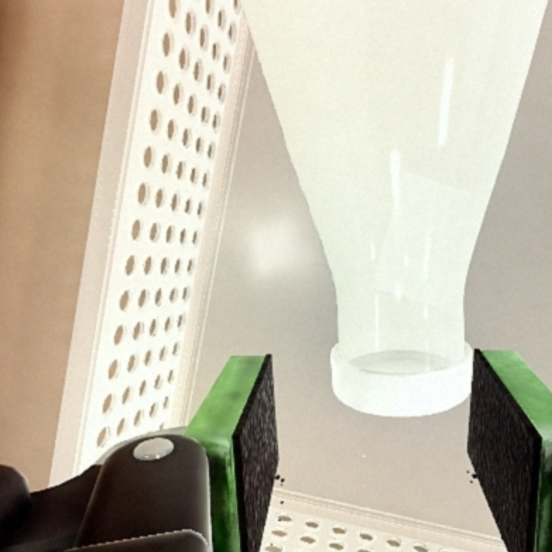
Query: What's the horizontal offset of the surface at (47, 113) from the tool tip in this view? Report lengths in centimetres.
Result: left by 14.0
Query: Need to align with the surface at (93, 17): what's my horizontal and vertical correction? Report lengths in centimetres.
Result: left by 11.7 / up by 11.2
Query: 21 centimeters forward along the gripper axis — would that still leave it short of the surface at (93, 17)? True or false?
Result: false
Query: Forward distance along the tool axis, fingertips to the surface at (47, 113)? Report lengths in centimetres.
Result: 14.5
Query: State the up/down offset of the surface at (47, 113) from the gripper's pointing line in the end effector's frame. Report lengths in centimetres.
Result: up by 7.2
